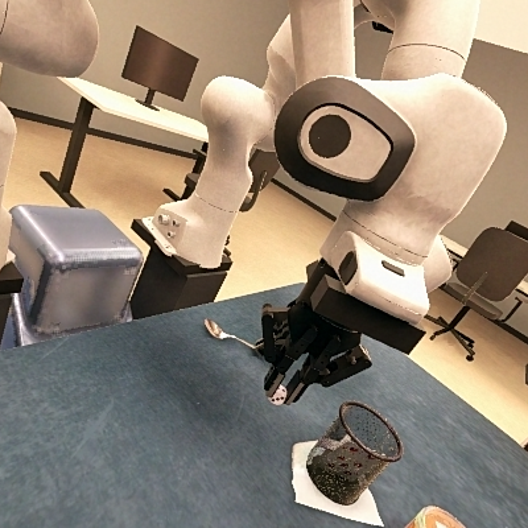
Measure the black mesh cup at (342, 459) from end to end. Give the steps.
Physical size ~ 12.7 cm
Edges: (316, 486), (384, 418)
Size in the image = sqrt((384 - 316)**2 + (486 - 418)**2) = 96 px
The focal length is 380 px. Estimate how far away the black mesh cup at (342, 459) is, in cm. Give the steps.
Distance from the camera = focal length * physical size / size in the image = 380 * 12.7 / 96 = 50.3 cm
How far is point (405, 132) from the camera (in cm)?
29.0
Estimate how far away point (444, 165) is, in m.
0.293
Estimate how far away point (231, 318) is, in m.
0.765
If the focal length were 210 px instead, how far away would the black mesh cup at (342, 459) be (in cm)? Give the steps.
Distance from the camera = focal length * physical size / size in the image = 210 * 12.7 / 96 = 27.8 cm
